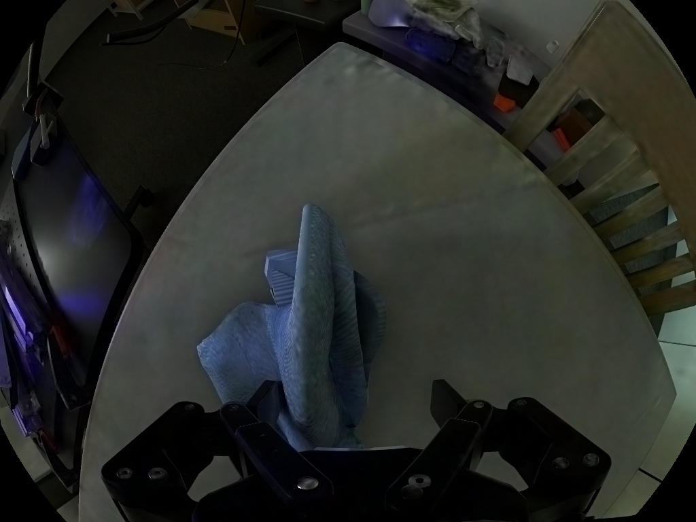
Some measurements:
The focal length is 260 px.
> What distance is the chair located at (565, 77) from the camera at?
13.6 cm
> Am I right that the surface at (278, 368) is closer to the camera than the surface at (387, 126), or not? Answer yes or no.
yes
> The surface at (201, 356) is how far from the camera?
14.5 cm
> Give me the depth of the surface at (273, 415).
11.5 cm
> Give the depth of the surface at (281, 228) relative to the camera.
16.9 cm
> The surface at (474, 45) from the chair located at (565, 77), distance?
54.9 cm
